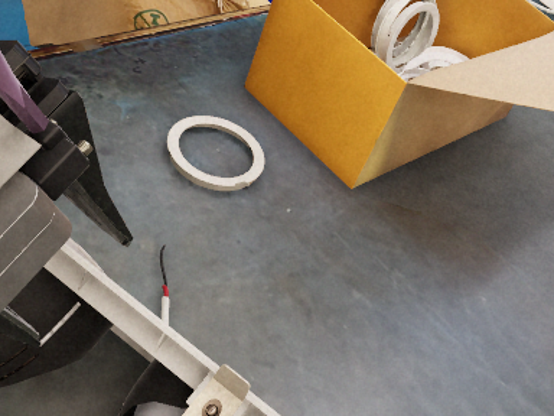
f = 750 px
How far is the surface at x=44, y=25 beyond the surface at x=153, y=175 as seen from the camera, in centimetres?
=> 40.7 cm.
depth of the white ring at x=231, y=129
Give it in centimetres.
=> 66.8 cm.
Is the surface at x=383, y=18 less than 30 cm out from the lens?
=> No.
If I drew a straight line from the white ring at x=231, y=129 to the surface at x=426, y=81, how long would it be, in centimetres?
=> 17.6 cm.
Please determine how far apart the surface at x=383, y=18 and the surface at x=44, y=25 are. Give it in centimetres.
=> 48.5 cm.
